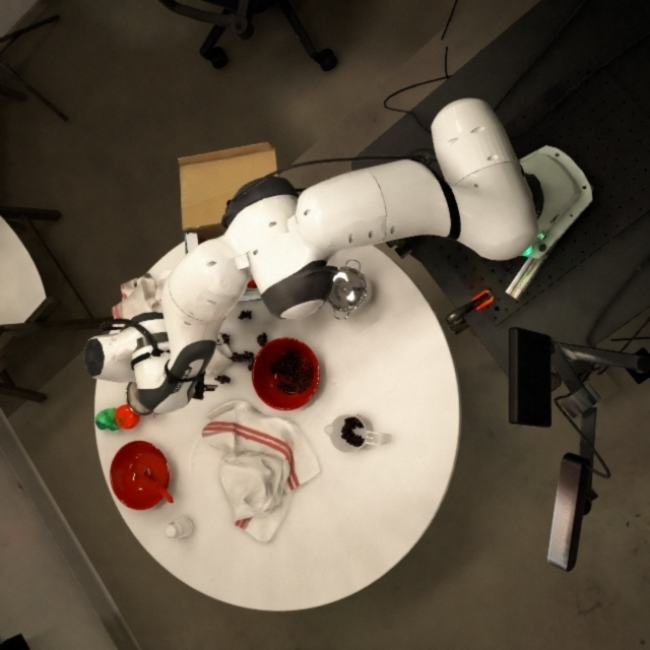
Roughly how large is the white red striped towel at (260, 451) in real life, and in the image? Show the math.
Actual span: about 28.0 cm
Edge pixels: (243, 401), (284, 516)
Span in pixels = sqrt((284 - 243)^2 + (516 - 401)^2) = 122 px
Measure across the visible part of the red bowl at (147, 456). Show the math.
Actual span: about 16.0 cm
Edge pixels: (140, 440), (140, 509)
Span in pixels = 509 - 440 = 69 px
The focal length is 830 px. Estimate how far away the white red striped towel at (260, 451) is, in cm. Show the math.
Depth = focal length * actual span / span in pixels = 830 * 28.0 / 122 = 190.5 cm
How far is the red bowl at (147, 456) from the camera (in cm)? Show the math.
Depth = focal length * actual span / span in pixels = 830 * 16.0 / 69 = 192.5 cm
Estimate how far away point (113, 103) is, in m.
2.99
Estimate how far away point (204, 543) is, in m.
1.96
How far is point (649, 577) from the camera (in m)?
2.31
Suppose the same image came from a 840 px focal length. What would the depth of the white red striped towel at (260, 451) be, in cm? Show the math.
Depth = focal length * actual span / span in pixels = 840 * 28.0 / 122 = 192.8 cm
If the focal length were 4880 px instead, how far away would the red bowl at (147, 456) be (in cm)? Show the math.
Depth = focal length * actual span / span in pixels = 4880 * 16.0 / 69 = 1131.6 cm
